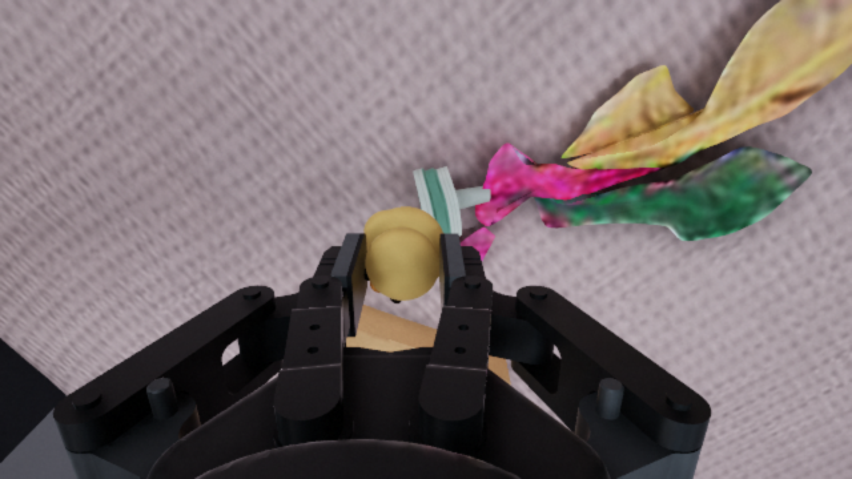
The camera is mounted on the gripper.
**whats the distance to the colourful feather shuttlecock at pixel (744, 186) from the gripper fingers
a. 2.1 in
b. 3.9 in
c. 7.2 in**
c.

